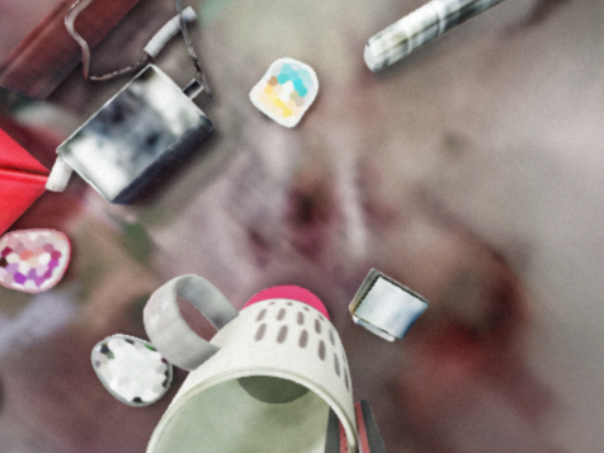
the black box at (128, 141) depth (from camera)	8.4 inches.
closest to lens, the purple sticker at (5, 263) or the small white-topped block at (381, 291)	The small white-topped block.
the white sticker at (149, 376) minus the surface at (376, 443) depth	5.6 inches.
distance the surface at (194, 426) to the surface at (315, 373)	3.8 inches.
measured distance the white sticker at (149, 376) to the small white-topped block at (381, 291)	8.9 inches.
distant one of the surface at (47, 239), the surface at (194, 426)	The surface at (47, 239).
camera-nearest of the surface at (315, 373) and the surface at (245, 378)	The surface at (315, 373).
